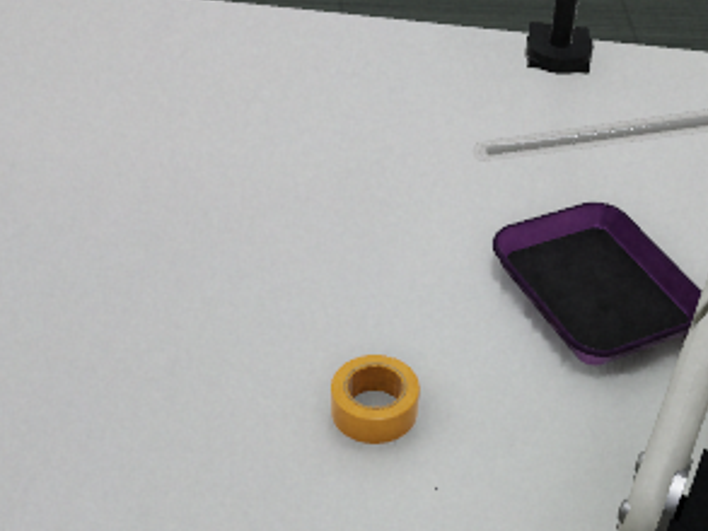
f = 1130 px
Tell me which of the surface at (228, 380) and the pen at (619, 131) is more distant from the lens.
the surface at (228, 380)
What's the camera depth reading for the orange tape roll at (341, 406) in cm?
roughly 52.2 centimeters
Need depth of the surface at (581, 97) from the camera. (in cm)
roughly 75.7 centimeters
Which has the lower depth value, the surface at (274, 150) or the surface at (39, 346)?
the surface at (39, 346)
